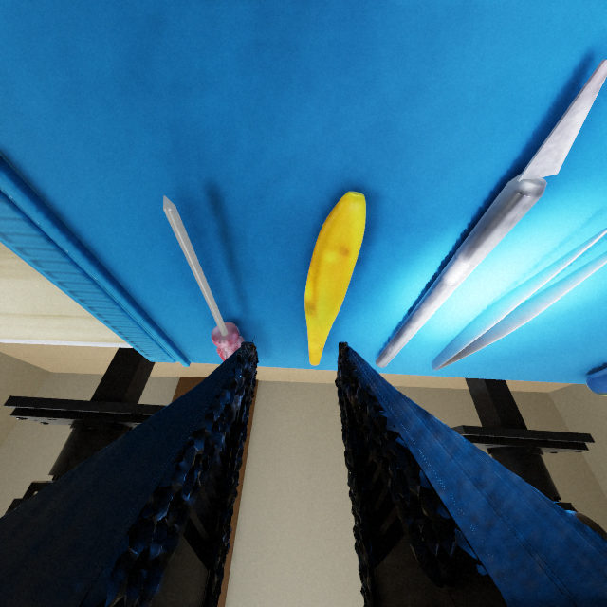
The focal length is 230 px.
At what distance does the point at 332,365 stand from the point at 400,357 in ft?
0.15

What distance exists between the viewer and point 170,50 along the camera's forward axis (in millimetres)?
44

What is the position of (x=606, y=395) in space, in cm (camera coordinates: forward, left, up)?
(15.5, -20.0, -6.0)

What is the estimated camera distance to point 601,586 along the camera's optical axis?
2.5 cm

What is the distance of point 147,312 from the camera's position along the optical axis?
0.398 feet

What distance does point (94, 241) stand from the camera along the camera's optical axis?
0.08 meters

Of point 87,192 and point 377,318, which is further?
point 377,318

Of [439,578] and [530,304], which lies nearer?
[439,578]

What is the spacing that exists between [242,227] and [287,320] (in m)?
0.06

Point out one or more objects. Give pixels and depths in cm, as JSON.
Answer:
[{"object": "silver hobby knife", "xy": [461, 265], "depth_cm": 7.7}, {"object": "thin silver tweezers", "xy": [489, 318], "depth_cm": 10.3}]

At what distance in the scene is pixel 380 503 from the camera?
61 millimetres

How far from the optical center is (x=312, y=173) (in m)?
0.06

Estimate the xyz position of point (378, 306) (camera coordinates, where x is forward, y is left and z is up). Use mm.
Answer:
(109, -35, -2)

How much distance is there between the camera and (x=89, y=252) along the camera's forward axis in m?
0.09

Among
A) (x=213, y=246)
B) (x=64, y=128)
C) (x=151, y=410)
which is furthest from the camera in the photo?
(x=151, y=410)

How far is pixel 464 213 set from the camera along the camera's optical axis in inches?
2.73

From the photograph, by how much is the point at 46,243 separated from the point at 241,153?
8.1cm

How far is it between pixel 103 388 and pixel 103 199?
38.2cm
